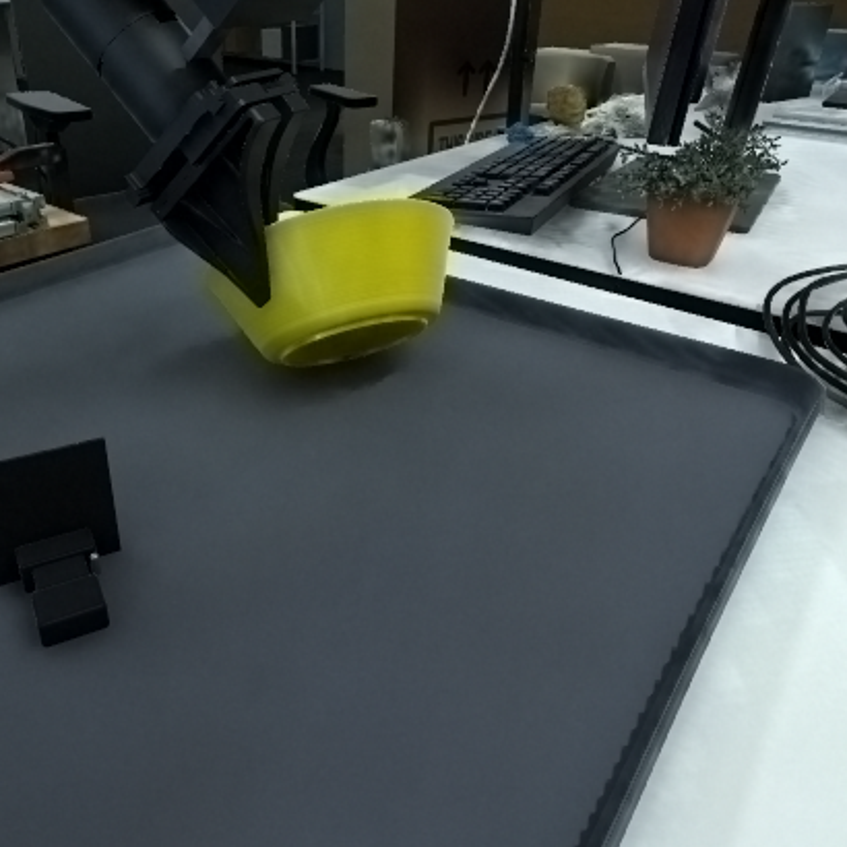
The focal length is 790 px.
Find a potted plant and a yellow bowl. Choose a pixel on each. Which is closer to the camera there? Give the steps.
Potted plant: at (695, 236), depth ~ 75.7 cm
Yellow bowl: at (321, 275), depth ~ 47.4 cm
Depths: 47.4 < 75.7
Answer: yellow bowl
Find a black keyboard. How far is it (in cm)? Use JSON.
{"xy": [534, 184], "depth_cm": 94.2}
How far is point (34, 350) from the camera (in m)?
0.598
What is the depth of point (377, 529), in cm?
42.4
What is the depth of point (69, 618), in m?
0.342
